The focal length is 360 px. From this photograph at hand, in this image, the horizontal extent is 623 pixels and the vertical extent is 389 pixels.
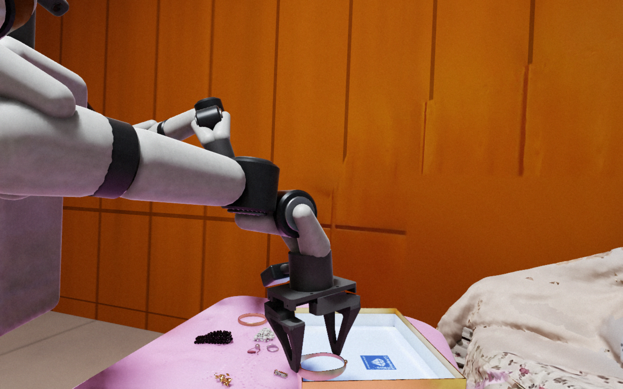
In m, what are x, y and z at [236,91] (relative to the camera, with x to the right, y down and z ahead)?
(-0.413, -0.570, 1.979)

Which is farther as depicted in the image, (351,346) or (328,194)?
(328,194)

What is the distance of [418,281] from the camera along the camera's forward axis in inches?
65.69

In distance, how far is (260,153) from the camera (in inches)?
76.02

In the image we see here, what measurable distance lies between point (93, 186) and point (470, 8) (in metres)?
1.81

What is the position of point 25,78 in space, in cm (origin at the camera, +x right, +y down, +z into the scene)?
(-17.4, -7.1, 21.8)

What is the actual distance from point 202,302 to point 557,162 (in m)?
1.89

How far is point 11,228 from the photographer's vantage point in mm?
500

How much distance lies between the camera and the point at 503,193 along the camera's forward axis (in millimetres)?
1559

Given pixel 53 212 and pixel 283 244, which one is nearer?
pixel 53 212

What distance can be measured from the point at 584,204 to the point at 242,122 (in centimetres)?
164.1

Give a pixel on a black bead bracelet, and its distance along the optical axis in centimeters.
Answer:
[216, 338], 68.2 centimeters

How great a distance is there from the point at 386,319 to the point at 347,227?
0.98 metres

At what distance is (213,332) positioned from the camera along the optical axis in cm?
68.6

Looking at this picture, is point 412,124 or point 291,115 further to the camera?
point 291,115

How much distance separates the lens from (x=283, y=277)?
51.6cm

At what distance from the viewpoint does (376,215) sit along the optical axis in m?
1.73

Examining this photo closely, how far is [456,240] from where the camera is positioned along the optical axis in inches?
63.67
